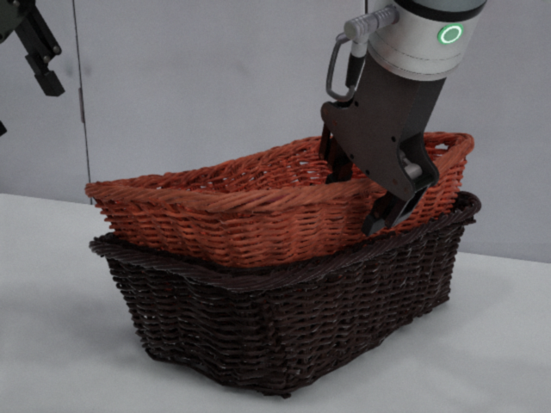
**Question:** In this image, is the dark brown basket @ x=404, y=286 over 130 cm away from the camera? Return a boolean.
**Answer:** False

**Question:** Tell which is farther away: the spot at x=85, y=2 or the spot at x=509, y=151.
**Answer:** spot at x=85, y=2

**Question:** How far from the camera would you say the spot at x=164, y=182 is, in cm? Just the number.
**Answer:** 69.2

**Question:** Distance of the spot at x=318, y=127 from the lens, in cm? Just the number.
**Answer:** 93.0

